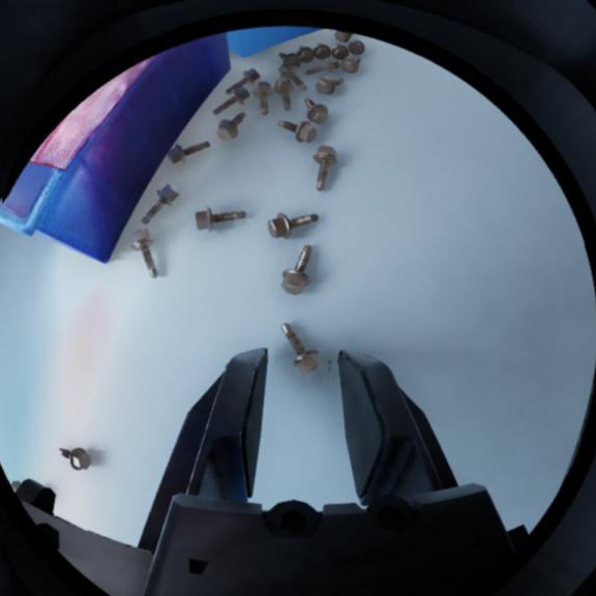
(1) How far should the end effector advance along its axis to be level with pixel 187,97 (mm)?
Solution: Roughly 54 mm
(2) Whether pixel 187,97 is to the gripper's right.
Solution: No
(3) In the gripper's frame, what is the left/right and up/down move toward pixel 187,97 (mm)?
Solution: Left 56 mm, then up 107 mm
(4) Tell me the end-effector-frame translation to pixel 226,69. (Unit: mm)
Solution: Left 43 mm, then up 133 mm, then forward 83 mm
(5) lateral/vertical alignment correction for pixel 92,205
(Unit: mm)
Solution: Left 81 mm, then up 57 mm
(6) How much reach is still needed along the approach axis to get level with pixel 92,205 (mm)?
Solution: Roughly 7 mm
